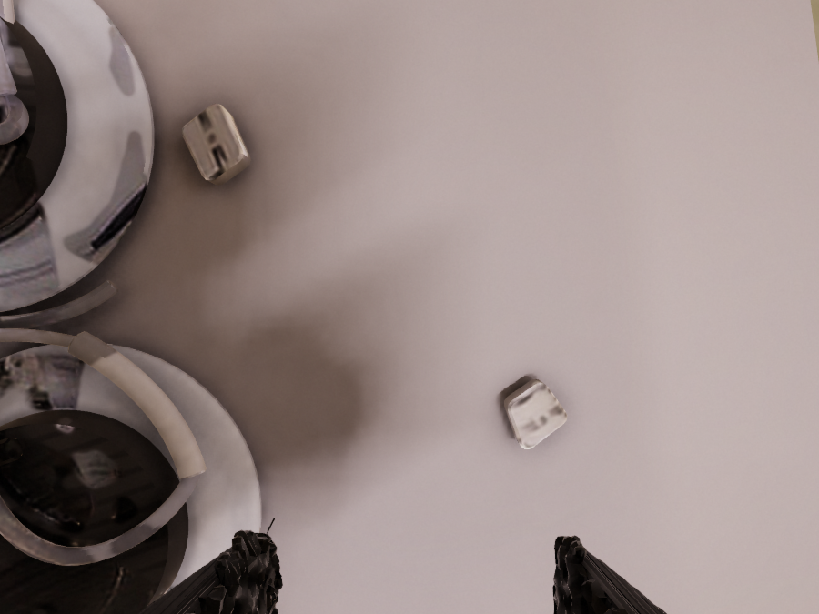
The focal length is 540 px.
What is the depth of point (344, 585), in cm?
20.2
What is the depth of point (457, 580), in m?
0.20
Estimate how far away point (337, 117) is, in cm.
18.8
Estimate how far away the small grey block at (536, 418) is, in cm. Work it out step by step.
Actual size: about 1.9 cm
Edge pixels: (516, 390), (548, 435)
Apparent size = sqrt((548 - 516)^2 + (435 - 390)^2) = 55 px
Depth = focal length * actual size / apparent size = 540 * 1.9 / 55 = 18.7 cm
